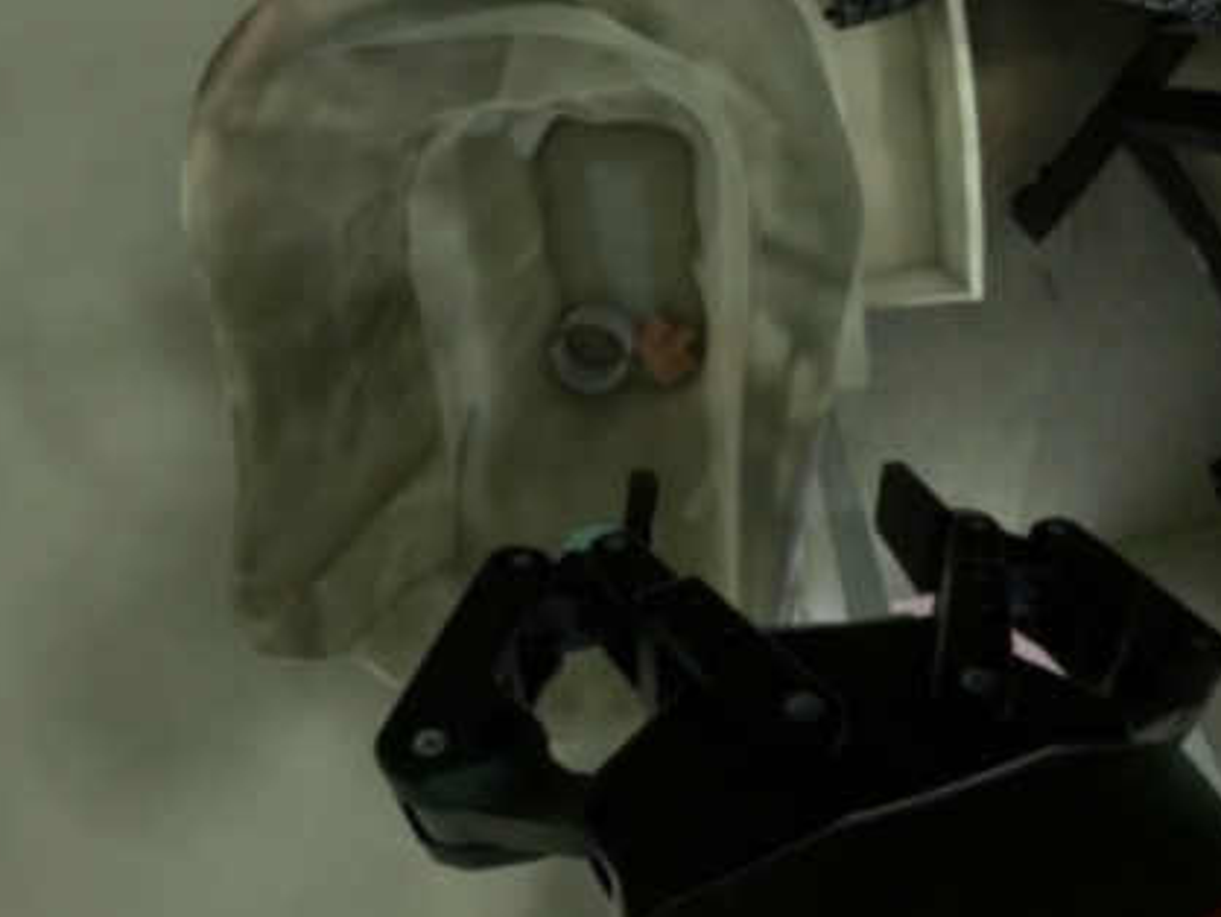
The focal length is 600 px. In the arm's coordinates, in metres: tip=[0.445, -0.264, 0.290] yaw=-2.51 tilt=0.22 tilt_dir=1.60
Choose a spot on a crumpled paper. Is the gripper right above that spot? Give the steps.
Crumpled paper: at (670, 348)
Going straight down, the gripper lands at: (746, 255)
Error right in the image ≈ -0.049 m
Error up in the image ≈ -0.053 m
Image right, in the arm's axes = (cos(yaw), sin(yaw)) = (cos(-2.51), sin(-2.51)) = (-0.807, -0.590)
Image up, in the arm's axes = (-sin(yaw), cos(yaw)) = (0.590, -0.807)
Move = error right × image right + error up × image up = -0.049 × (-0.807, -0.590) + (-0.053) × (0.590, -0.807) = (0.008, 0.072) m
Goal = tip + move = (0.445, -0.264) + (0.008, 0.072) = (0.453, -0.192) m
Length of the move = √(0.008² + 0.072²) = 0.072 m
Lined up (within 0.02 m)? 0.072 ≥ 0.02, so no
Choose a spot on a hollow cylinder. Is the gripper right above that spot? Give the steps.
Hollow cylinder: at (579, 375)
Going straight down, the gripper lands at: (746, 255)
Error right in the image ≈ -0.118 m
Error up in the image ≈ -0.086 m
Image right, in the arm's axes = (cos(yaw), sin(yaw)) = (cos(-2.51), sin(-2.51)) = (-0.807, -0.590)
Image up, in the arm's axes = (-sin(yaw), cos(yaw)) = (0.590, -0.807)
Move = error right × image right + error up × image up = -0.118 × (-0.807, -0.590) + (-0.086) × (0.590, -0.807) = (0.044, 0.139) m
Goal = tip + move = (0.445, -0.264) + (0.044, 0.139) = (0.489, -0.125) m
Length of the move = √(0.044² + 0.139²) = 0.146 m
Lined up (within 0.02 m)? 0.146 ≥ 0.02, so no
